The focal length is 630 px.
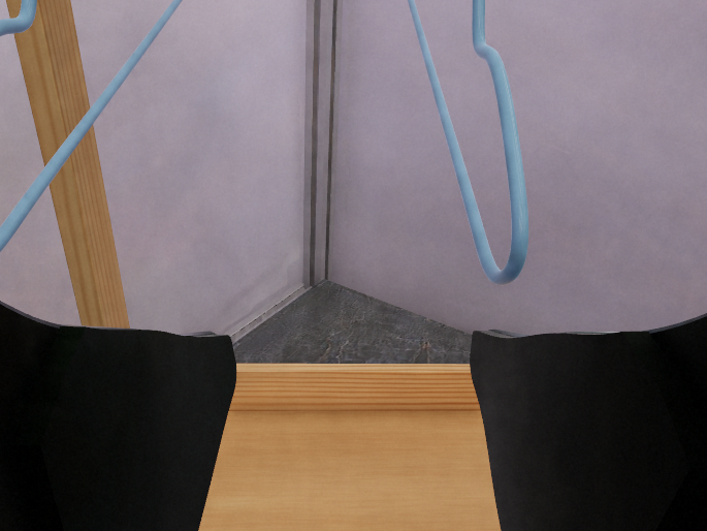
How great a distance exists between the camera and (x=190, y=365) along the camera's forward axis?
97 millimetres

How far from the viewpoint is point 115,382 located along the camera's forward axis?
2.51 inches

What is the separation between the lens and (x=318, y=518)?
0.488m

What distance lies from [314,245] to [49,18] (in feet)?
1.867

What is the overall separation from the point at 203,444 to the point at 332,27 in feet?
2.224

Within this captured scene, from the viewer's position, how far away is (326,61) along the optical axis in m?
0.712

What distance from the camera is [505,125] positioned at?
0.147 metres

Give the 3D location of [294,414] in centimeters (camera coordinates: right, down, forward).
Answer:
(-5.4, 13.7, 58.4)

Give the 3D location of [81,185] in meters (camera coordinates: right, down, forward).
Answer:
(-0.142, -0.042, 0.329)

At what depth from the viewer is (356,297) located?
782mm

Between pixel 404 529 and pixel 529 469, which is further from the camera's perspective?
pixel 404 529

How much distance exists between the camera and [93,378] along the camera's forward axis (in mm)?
58

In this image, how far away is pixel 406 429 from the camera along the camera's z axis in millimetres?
574

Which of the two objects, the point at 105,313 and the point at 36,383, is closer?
the point at 36,383

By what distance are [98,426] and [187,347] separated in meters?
0.034

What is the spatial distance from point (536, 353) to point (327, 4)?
2.202ft

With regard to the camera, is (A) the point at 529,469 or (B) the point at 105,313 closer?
(A) the point at 529,469

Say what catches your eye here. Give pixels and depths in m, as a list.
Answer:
- blue hanger (25, 207): 0.170 m
